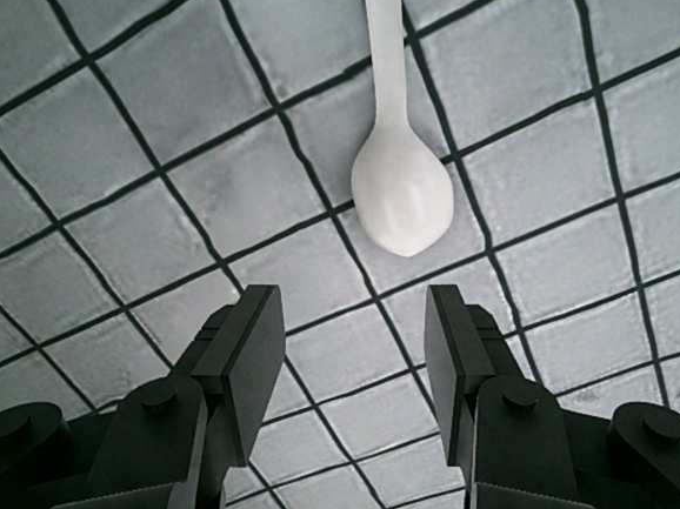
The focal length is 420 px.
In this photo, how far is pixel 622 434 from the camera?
2.11 inches

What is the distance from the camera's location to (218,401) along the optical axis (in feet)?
0.236

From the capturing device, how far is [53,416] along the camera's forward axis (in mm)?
64

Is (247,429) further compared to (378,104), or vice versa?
(378,104)

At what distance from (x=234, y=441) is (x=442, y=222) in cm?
9.9

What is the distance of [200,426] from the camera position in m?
0.063

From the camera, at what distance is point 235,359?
0.076m

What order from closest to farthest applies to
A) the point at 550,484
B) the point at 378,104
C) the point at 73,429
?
the point at 550,484 → the point at 73,429 → the point at 378,104

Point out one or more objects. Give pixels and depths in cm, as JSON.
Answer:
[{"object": "white spoon", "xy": [414, 181], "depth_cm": 13.7}]

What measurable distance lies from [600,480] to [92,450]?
7.2 centimetres

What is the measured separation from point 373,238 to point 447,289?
0.192 feet

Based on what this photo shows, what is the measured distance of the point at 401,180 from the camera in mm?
136

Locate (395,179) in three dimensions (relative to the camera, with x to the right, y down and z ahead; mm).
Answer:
(19, -24, 137)

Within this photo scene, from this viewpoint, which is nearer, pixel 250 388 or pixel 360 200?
pixel 250 388

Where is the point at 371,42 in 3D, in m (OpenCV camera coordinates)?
(0.010, -0.064, 0.131)

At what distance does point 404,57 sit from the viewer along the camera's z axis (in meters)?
0.131

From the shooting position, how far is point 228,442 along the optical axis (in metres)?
0.076

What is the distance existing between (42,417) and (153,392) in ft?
0.049
